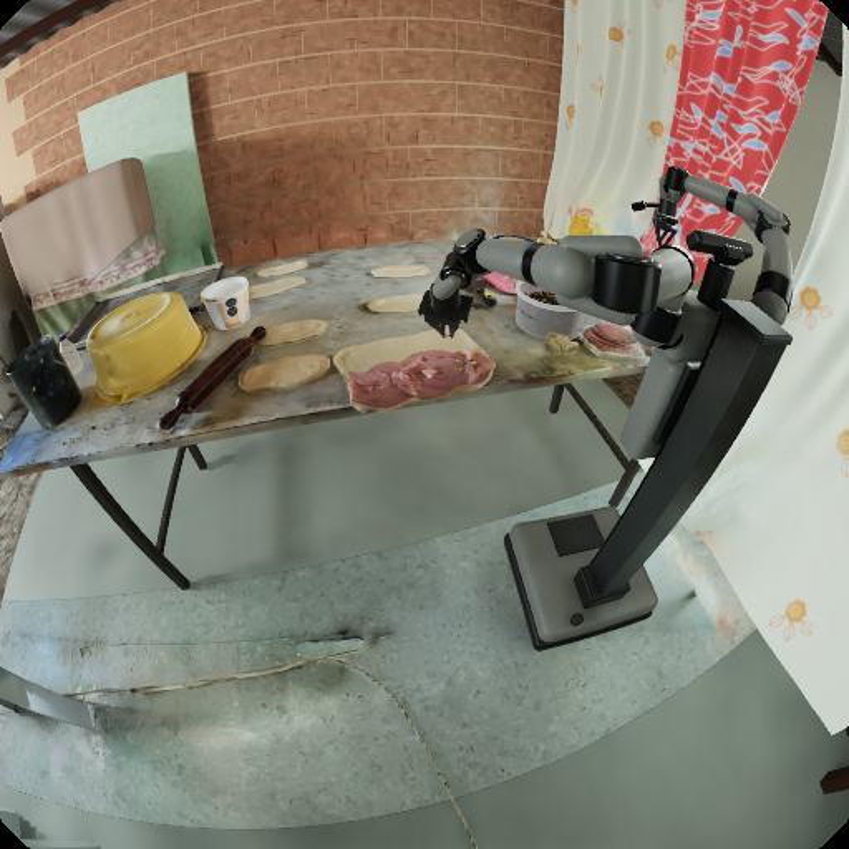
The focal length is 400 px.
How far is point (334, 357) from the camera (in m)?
0.888
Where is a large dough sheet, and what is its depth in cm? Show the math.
Location: (460, 344)
Opposite edges: (335, 365), (472, 341)
Size in the image = √((472 − 335)² + (365 − 341)²) = 139 px
Physical size ≈ 32.5 cm
Depth = focal length × physical size ÷ size in the image = 400 × 32.5 ÷ 139 = 93.5 cm
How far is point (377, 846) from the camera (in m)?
0.726
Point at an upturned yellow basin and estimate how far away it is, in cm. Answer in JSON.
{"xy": [163, 352], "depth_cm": 82.6}
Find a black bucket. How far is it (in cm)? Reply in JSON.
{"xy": [45, 365], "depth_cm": 66.2}
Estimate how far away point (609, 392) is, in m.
2.309
